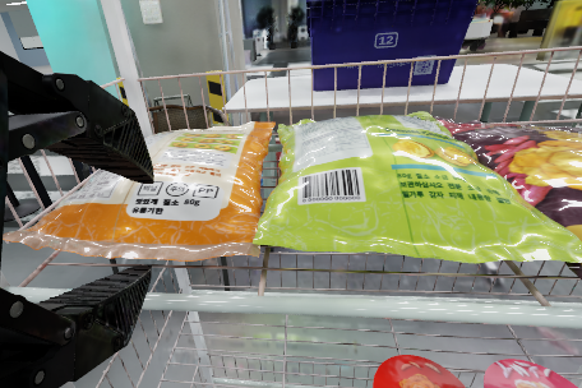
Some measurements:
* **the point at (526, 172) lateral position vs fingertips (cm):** right by 25.1
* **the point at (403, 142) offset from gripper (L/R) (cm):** right by 17.0
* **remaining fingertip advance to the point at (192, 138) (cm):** 8.4
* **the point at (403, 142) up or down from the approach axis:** up
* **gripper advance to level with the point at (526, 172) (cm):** 3.4
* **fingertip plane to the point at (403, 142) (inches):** 1.1
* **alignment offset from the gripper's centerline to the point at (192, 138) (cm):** left by 0.2, then up by 8.1
